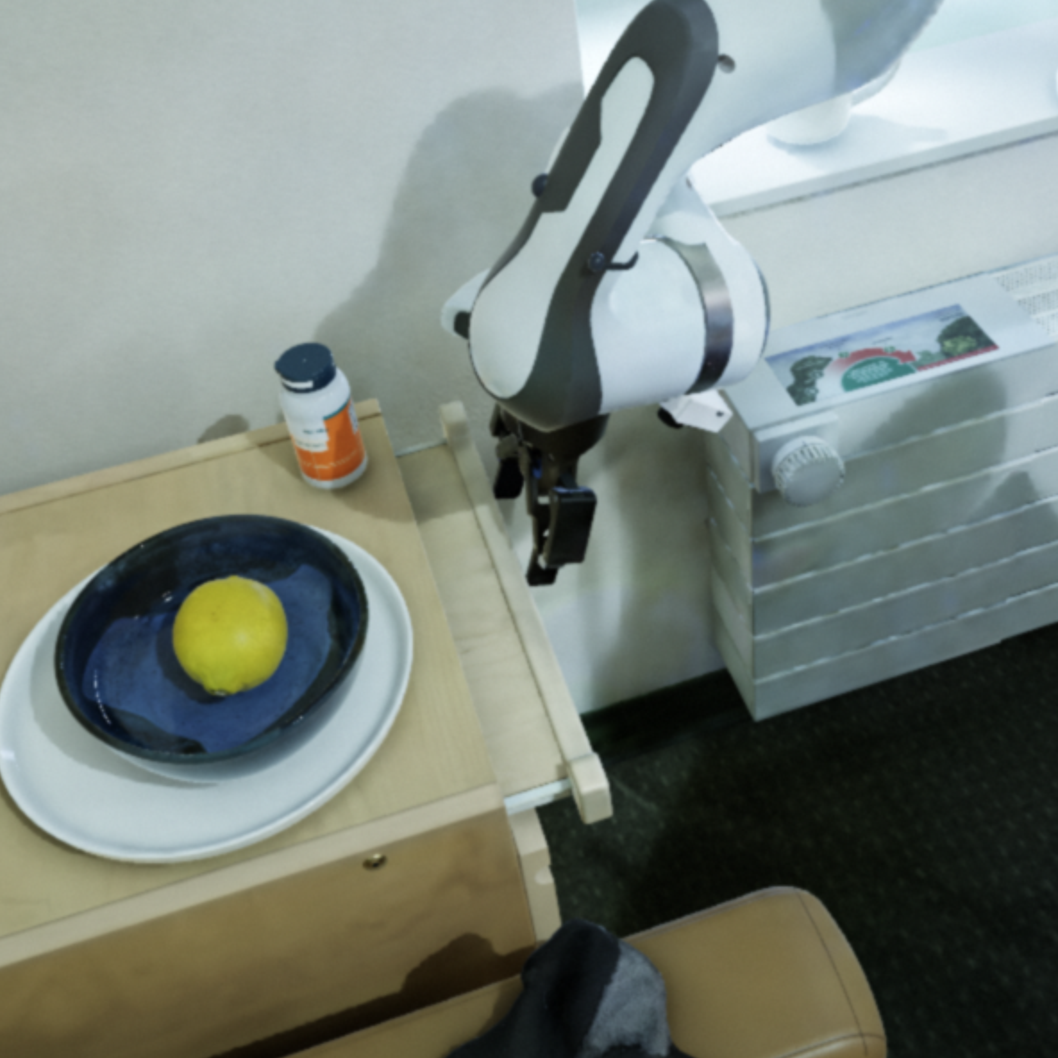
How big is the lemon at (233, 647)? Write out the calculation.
Physical size: about 7.1 cm
Opposite edges: (216, 579), (244, 691)
Size in pixels = sqrt((244 - 216)^2 + (691 - 579)^2) = 115 px
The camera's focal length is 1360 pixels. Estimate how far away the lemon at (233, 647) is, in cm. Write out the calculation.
Distance = focal length * physical size / size in pixels = 1360 * 7.1 / 115 = 84.0 cm
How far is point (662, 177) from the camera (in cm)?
65.4
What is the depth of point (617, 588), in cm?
145.5
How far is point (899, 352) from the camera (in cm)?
124.7
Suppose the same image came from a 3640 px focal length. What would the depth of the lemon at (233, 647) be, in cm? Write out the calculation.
Distance = focal length * physical size / size in pixels = 3640 * 7.1 / 115 = 224.7 cm
